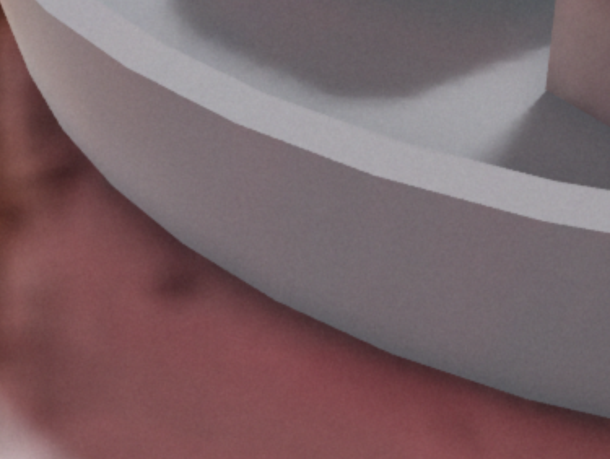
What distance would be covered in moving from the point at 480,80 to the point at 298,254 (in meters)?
0.033

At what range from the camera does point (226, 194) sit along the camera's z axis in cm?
9.6

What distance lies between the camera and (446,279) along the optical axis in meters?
0.088

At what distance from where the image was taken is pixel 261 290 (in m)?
0.104

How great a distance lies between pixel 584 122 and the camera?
11.3 cm

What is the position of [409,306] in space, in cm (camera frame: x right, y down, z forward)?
(0.8, 0.6, 9.3)

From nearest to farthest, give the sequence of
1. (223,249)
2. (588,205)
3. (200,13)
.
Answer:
(588,205) < (223,249) < (200,13)

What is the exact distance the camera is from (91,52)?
9.6 centimetres

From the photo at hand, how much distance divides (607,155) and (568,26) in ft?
0.040

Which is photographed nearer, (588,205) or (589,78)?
(588,205)

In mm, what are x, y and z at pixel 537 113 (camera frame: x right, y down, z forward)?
(22, -11, 114)

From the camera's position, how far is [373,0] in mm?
129

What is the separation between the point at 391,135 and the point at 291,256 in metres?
0.022

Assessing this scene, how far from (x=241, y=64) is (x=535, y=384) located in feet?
0.154

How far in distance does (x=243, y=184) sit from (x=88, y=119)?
0.073 feet

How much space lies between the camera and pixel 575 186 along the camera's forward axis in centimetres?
8.0

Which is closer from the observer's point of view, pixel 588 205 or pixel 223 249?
pixel 588 205

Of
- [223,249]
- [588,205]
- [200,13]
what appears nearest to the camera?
[588,205]

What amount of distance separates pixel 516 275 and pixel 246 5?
5.7 centimetres

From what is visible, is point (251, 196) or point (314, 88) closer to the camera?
point (251, 196)

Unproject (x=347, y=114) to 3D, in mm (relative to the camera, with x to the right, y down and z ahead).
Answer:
(4, -11, 115)

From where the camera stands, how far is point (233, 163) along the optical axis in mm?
91

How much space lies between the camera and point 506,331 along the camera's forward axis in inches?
3.52
